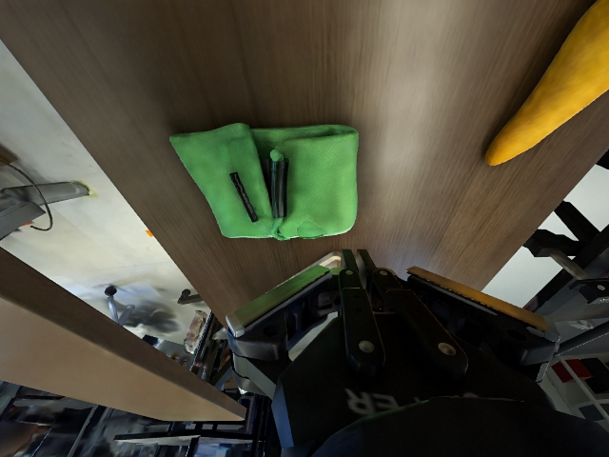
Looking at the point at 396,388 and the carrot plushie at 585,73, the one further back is the carrot plushie at 585,73.
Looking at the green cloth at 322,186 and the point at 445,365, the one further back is the green cloth at 322,186.
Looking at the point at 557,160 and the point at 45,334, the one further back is the point at 557,160.
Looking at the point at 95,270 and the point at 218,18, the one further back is the point at 95,270.
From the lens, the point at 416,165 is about 0.187 m away.
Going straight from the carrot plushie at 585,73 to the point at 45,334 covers 0.347 m.
